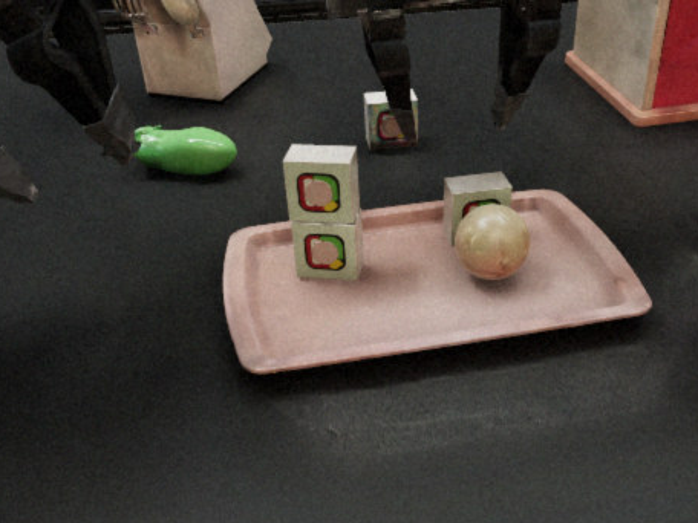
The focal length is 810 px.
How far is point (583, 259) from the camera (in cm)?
47.5
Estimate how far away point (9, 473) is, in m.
0.361
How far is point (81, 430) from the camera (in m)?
0.381
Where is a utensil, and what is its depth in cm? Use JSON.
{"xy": [175, 8], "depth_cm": 60.5}
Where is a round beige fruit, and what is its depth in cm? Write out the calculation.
Pixel: (492, 234)
Opposite edges: (465, 268), (518, 215)
Apparent size = sqrt((518 - 465)**2 + (268 - 215)**2) = 75 px
Actual size ~ 4.1 cm
Distance = focal length * actual size / apparent size = 810 * 4.1 / 75 = 44.3 cm
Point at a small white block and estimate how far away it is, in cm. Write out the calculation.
Pixel: (334, 173)
Opposite edges: (321, 145), (321, 221)
Apparent size = 221 - 145 = 76 px
Actual size ~ 4.1 cm
Distance = focal length * actual size / apparent size = 810 * 4.1 / 76 = 43.7 cm
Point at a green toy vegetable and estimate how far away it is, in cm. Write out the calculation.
Pixel: (216, 152)
Opposite edges: (184, 174), (186, 128)
Apparent size = sqrt((186 - 184)**2 + (174 - 128)**2) = 46 px
Actual size ~ 3.2 cm
Distance = focal length * actual size / apparent size = 810 * 3.2 / 46 = 56.3 cm
